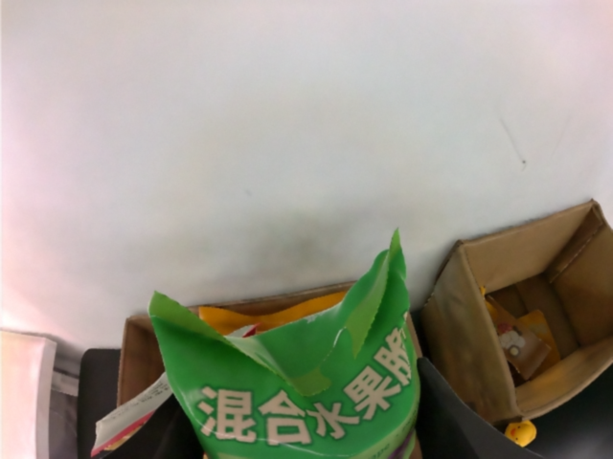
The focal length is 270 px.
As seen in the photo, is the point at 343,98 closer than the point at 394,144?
Yes

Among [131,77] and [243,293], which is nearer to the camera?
[131,77]

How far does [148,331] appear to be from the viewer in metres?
0.282

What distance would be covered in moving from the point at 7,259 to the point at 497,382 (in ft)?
1.571

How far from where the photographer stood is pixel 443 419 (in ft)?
0.215

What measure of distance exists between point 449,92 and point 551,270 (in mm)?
425

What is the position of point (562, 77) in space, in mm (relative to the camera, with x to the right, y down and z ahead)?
(171, -101, 100)

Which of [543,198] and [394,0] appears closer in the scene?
[394,0]

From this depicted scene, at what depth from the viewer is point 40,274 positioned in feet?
0.604

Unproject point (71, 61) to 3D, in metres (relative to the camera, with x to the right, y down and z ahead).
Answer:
(-0.105, -0.075, 0.070)

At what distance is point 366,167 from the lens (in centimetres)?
15.1

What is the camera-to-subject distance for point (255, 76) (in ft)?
0.330

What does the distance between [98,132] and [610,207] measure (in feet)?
2.257

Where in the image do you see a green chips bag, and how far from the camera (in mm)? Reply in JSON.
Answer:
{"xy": [266, 382], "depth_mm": 68}

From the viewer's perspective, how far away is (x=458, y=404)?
68 mm

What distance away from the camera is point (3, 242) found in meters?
0.137

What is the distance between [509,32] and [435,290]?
0.883 ft

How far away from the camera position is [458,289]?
0.729 feet
